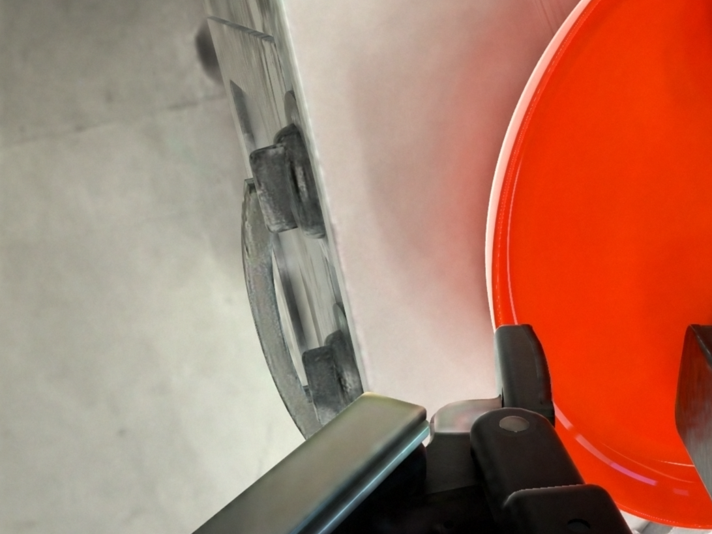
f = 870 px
Input: Give the distance from the end effector fingertips to the toy oven knob near (298, 208). In mm, please.
Output: 138 mm.
Input: Which way must you shift to be aligned with the spot at (250, 197): left or right?
Output: Left.
Input: tool tip to the spot at (259, 291), distance please
In mm, please.
Output: 206 mm from the fingertips.
Input: Could you work out how far sideways the hand has to go to line up with the spot at (648, 293)? In mm, please.
Output: Roughly 26 mm to the right for the spot at (648, 293).
